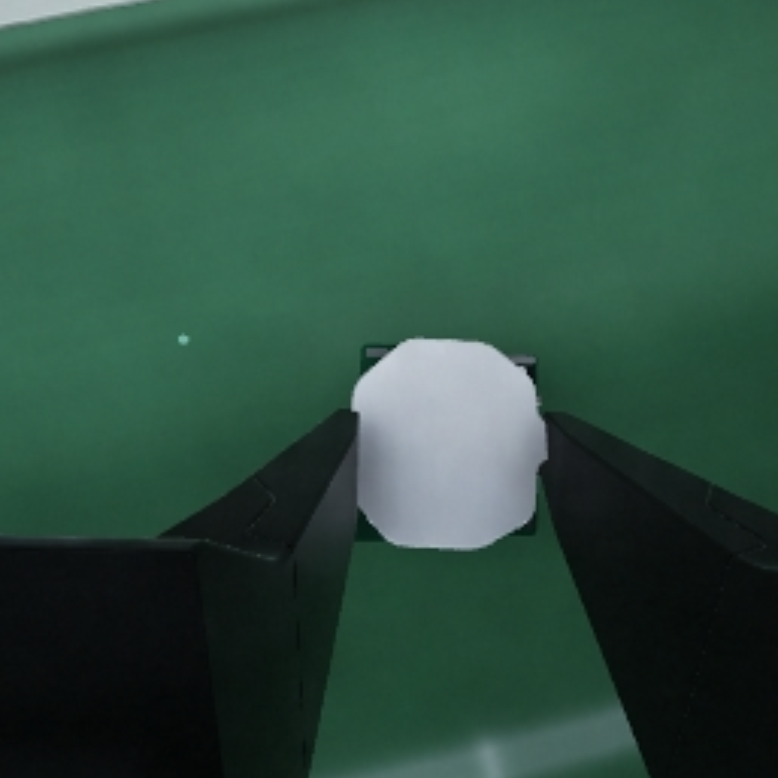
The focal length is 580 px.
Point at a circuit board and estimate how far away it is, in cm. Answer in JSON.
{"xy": [479, 461], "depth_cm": 10.3}
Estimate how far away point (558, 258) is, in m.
0.17
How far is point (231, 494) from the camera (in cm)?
7.0
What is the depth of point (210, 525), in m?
0.06
